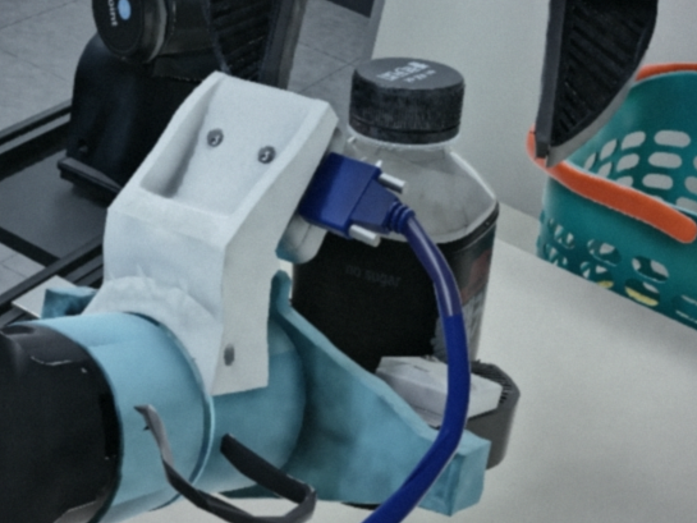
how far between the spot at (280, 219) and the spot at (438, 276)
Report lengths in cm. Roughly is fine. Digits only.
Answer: 5
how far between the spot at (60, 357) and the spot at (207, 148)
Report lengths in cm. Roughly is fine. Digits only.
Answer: 9
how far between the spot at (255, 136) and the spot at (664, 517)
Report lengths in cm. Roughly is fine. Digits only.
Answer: 36
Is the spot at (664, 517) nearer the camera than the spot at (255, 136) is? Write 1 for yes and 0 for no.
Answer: 0
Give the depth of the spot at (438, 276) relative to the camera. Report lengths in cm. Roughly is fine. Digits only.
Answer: 37
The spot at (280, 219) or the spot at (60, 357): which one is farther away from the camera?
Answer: spot at (280, 219)
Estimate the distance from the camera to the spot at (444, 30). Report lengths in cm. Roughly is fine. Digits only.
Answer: 116
